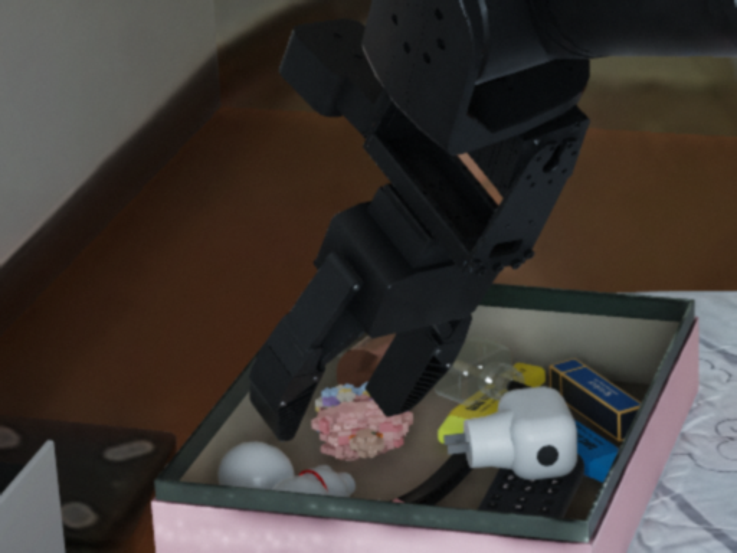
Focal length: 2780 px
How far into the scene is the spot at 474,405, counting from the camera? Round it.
1.6 m
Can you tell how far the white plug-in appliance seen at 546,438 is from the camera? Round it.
1.5 m
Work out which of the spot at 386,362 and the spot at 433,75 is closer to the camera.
the spot at 433,75
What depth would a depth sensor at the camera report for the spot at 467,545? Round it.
1.4 m
